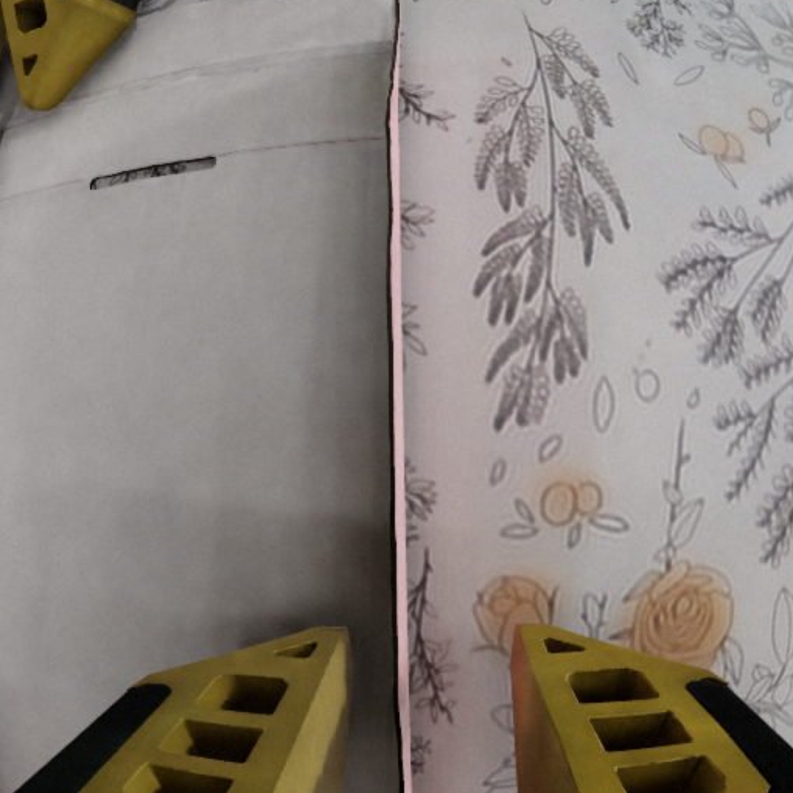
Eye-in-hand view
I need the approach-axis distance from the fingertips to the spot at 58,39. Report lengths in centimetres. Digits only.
5.7
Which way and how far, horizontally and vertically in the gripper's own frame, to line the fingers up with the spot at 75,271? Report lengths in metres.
left by 0.091, up by 0.061
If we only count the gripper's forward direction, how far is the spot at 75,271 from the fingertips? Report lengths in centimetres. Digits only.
5.1
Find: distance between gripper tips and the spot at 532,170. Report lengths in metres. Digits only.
0.104
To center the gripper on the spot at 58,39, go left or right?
left
